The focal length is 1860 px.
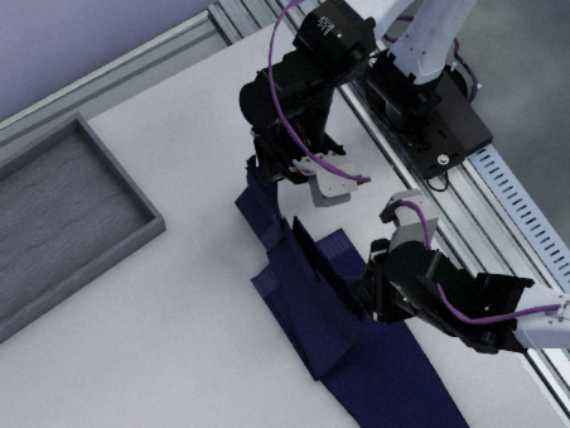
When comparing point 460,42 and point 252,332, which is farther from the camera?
point 460,42

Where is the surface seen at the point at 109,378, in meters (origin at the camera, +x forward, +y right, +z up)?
(2.426, -0.230, -0.214)

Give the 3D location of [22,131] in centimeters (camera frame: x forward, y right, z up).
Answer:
(261.2, -37.0, 11.5)

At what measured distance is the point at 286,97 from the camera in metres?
2.177

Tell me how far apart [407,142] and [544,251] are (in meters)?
0.235

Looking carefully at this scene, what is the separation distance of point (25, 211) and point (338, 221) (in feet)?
1.395

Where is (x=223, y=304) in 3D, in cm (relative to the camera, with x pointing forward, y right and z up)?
(246.7, -8.1, -12.0)

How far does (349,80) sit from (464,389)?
18.25 inches

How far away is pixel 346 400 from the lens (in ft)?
7.887

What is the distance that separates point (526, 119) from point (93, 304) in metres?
0.651

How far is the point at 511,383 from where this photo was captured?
241.7cm

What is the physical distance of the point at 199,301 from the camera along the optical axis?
2.470 meters

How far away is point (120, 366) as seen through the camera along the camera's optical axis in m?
2.433

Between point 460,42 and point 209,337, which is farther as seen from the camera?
point 460,42

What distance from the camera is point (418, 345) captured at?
2435 mm

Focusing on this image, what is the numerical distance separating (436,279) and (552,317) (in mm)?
135

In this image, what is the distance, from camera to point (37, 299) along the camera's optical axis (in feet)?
7.975

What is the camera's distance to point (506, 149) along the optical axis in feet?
8.407

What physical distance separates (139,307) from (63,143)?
0.877ft

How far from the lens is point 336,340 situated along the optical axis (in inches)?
93.97

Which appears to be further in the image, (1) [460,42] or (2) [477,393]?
(1) [460,42]
